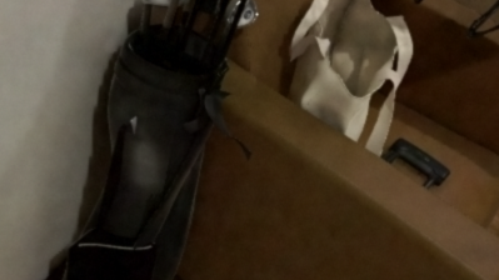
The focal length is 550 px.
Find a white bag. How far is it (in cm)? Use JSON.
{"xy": [348, 39], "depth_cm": 121.8}
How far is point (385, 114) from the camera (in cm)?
100.9
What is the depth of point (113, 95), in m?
0.932
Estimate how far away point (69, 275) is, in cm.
113.1
